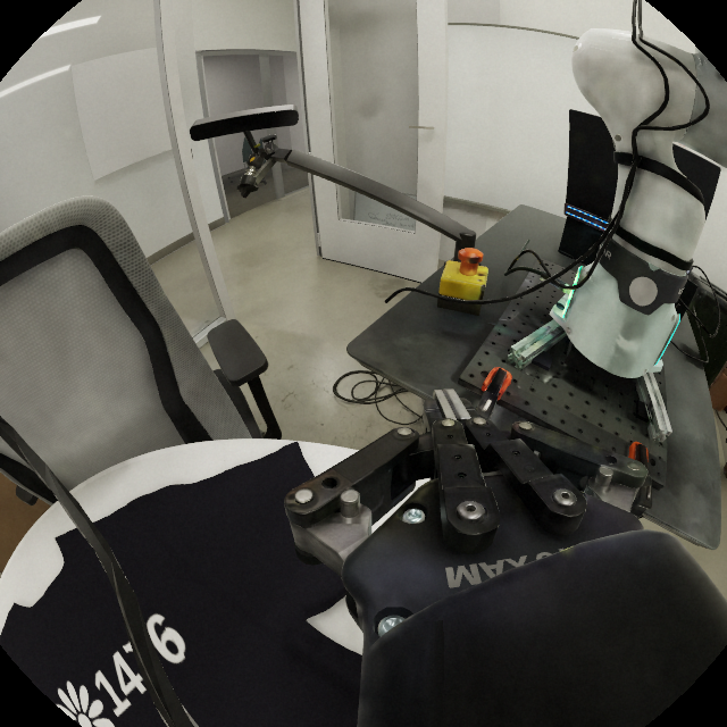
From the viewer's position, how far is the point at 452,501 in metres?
0.069

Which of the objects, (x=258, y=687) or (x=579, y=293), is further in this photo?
(x=579, y=293)

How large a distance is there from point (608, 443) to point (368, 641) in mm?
377

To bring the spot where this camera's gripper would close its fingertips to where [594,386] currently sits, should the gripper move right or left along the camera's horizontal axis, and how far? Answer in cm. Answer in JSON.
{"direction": "right", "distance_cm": 26.9}

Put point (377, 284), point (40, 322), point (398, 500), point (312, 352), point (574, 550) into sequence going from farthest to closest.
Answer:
point (377, 284), point (312, 352), point (40, 322), point (398, 500), point (574, 550)

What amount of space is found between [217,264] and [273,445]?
5.006 feet

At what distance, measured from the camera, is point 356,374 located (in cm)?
147.2

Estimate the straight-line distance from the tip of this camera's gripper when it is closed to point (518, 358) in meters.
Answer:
0.258

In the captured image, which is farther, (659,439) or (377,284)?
(377,284)

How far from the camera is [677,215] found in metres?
0.170

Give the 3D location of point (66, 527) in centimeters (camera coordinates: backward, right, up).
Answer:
(-25.5, -40.9, -22.6)

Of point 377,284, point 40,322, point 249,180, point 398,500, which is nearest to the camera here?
point 398,500

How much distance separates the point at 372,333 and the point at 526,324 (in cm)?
24.1

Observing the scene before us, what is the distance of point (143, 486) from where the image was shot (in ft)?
1.041

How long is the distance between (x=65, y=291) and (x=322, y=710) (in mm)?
438

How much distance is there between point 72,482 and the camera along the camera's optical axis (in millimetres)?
363

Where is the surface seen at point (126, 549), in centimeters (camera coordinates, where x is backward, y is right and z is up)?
(-25.1, -27.6, -21.6)

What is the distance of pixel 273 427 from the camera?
0.745 metres

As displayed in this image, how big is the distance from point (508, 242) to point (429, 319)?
0.423m

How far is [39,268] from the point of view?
0.517ft

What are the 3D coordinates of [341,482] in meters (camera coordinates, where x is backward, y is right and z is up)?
(-0.090, -0.007, -0.035)

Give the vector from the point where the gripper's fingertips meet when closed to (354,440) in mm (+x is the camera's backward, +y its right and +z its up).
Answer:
(-1052, -76, -277)

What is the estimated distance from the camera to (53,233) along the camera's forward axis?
0.147m

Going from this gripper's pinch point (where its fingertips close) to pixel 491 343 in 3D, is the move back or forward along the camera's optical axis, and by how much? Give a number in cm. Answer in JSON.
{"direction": "forward", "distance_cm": 24.9}

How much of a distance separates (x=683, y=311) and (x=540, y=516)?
0.806 meters

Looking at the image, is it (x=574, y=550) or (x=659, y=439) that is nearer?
(x=574, y=550)

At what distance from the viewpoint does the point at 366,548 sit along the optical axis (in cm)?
6.6
